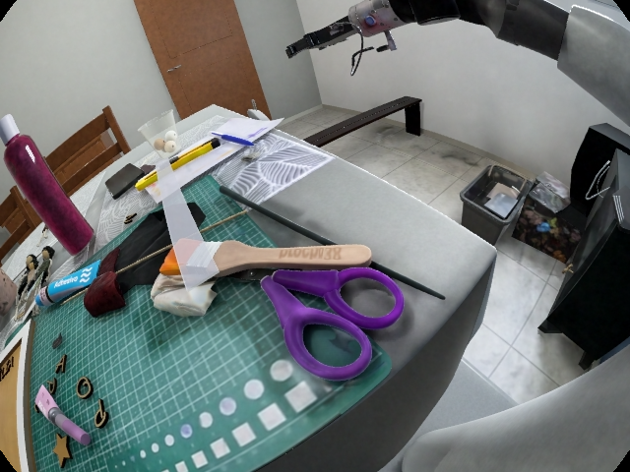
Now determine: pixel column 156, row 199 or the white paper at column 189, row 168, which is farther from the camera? the white paper at column 189, row 168
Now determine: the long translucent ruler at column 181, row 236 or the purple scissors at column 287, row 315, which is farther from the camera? the long translucent ruler
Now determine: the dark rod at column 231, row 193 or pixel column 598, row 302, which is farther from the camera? pixel column 598, row 302
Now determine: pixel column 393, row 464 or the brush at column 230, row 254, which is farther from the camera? pixel column 393, row 464
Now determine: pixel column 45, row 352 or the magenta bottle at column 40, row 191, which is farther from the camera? the magenta bottle at column 40, row 191
